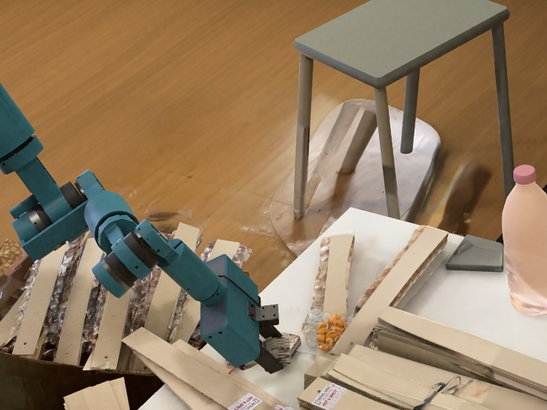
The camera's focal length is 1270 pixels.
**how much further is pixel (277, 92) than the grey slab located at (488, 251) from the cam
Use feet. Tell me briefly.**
Something like 5 ft.

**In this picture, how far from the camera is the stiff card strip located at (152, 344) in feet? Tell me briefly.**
Roughly 7 ft.

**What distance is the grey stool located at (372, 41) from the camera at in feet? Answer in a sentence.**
The grey stool located at (372, 41) sits about 9 ft away.

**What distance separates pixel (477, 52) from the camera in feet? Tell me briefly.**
About 12 ft from the camera.

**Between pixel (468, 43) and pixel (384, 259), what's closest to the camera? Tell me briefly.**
Pixel (384, 259), I think.

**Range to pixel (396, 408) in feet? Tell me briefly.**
6 ft, roughly.

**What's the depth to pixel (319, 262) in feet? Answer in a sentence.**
It's about 7 ft away.

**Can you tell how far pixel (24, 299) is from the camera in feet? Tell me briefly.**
About 7 ft.

